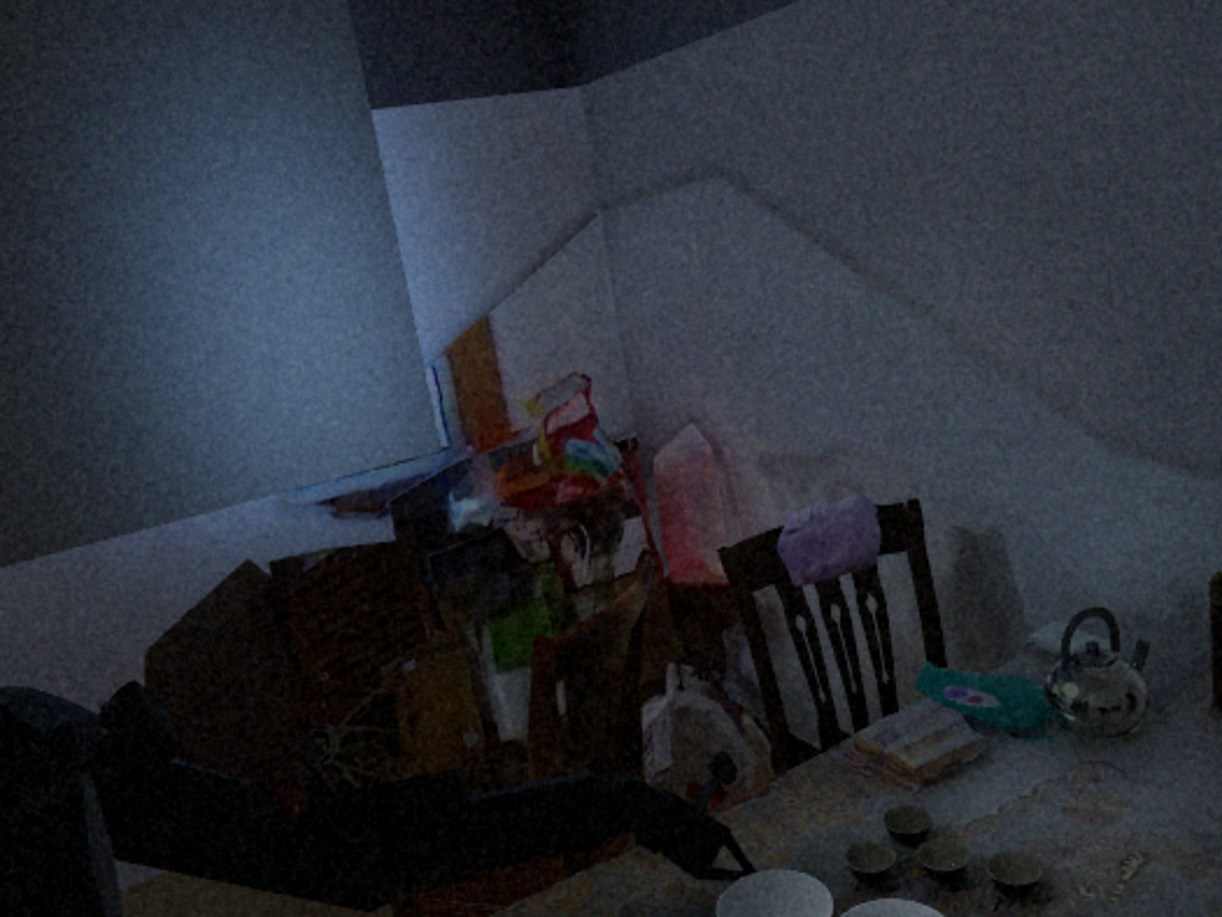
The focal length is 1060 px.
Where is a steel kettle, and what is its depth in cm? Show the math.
Position in the image: (1111, 685)
Edge pixels: (1081, 735), (1119, 637)
Apparent size = √((1119 - 1081)² + (735 - 637)²) = 105 px
Actual size ≈ 15.7 cm
Distance from the camera = focal length · actual size / apparent size = 1060 · 15.7 / 105 = 158.5 cm
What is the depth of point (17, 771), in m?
0.793
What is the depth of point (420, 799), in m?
1.169
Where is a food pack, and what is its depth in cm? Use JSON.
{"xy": [892, 745], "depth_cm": 150.8}
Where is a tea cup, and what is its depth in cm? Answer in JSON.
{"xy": [934, 855], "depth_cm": 130.0}
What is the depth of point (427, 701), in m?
2.373
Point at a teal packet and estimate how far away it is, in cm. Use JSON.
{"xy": [1025, 711], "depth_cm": 158.9}
